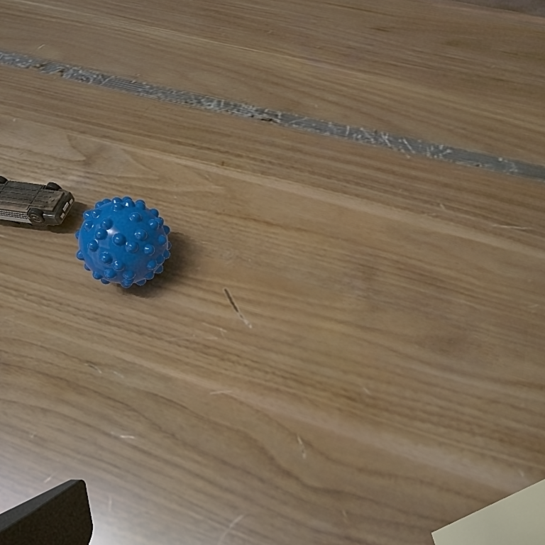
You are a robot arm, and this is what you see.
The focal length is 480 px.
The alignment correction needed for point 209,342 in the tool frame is 8.2 centimetres left and 6.3 centimetres down.
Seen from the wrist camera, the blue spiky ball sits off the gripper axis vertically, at 0.3 centimetres up.
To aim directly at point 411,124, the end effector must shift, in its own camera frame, up.
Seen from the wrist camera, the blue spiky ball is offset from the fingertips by 12.9 centimetres left.
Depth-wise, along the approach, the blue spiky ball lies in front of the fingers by 21.8 centimetres.
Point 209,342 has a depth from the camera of 32.8 centimetres.
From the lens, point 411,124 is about 45.2 centimetres away.
